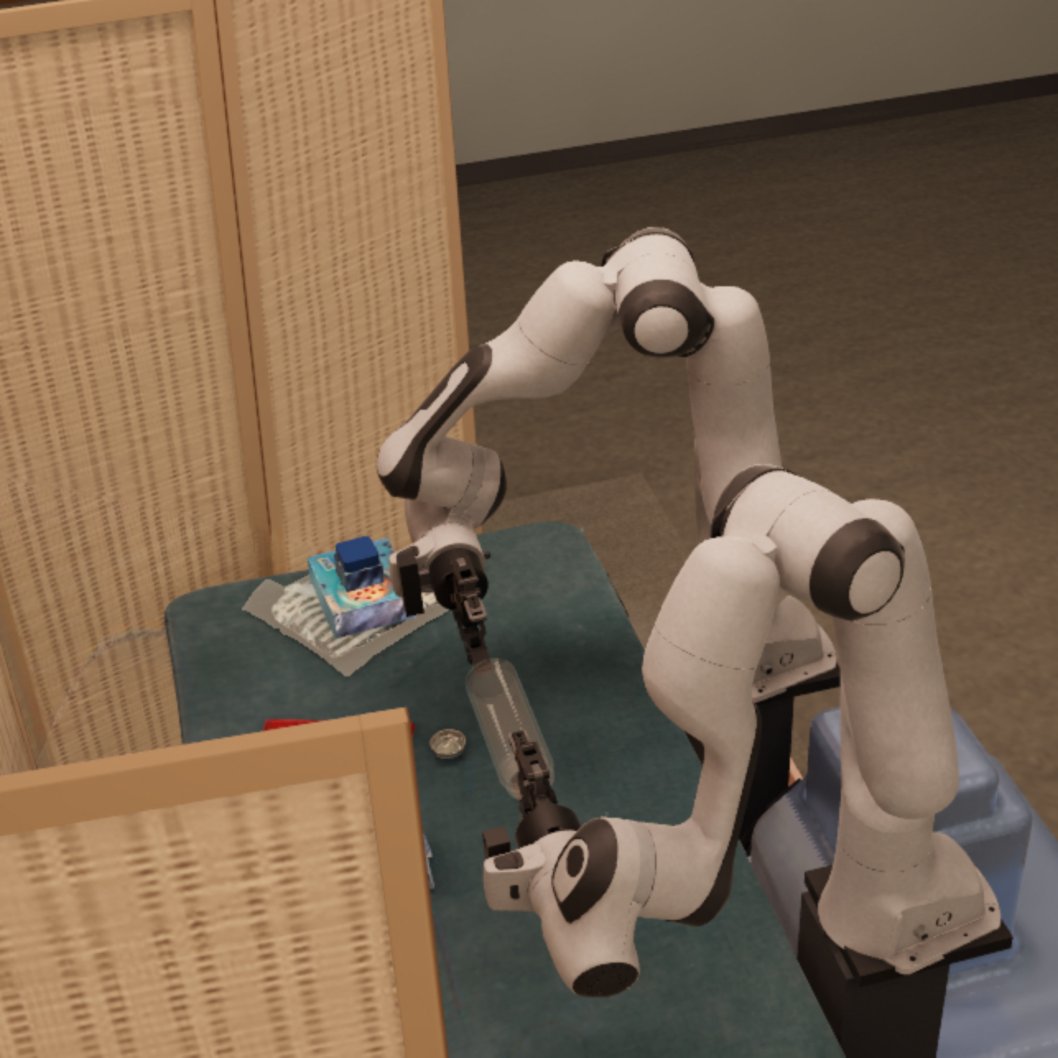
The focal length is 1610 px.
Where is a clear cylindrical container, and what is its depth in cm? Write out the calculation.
Pixel: (486, 680)
Endpoints: (483, 737), (534, 716)
Size in pixels = √((534 - 483)² + (737 - 716)²) = 55 px
Actual size ≈ 6.6 cm
Depth = focal length · actual size / size in pixels = 1610 · 6.6 / 55 = 193.2 cm
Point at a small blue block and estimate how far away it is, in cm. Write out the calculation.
Pixel: (359, 556)
Endpoints: (351, 539), (364, 587)
Size in pixels = √((364 - 351)² + (587 - 539)²) = 50 px
Actual size ≈ 7.9 cm
Depth = focal length · actual size / size in pixels = 1610 · 7.9 / 50 = 254.4 cm
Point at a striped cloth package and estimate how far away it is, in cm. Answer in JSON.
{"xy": [308, 621], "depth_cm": 255.8}
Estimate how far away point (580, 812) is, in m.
2.22
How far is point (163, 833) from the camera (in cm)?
101.3
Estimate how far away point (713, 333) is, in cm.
207.3
